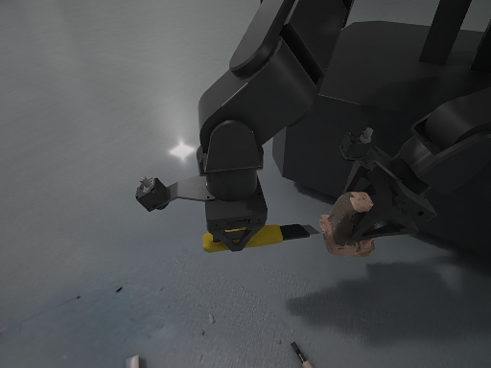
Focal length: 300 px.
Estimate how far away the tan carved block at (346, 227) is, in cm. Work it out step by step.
Physical span ≈ 9.0 cm
Endpoints: (344, 193), (348, 254)
Span in the image = √((348 - 344)² + (254 - 193)²) = 61 px
Distance = focal length × physical span / span in the image = 300 × 9.0 / 61 = 44.3 cm
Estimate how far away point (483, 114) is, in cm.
30.9
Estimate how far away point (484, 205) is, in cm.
46.0
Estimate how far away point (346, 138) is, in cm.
34.7
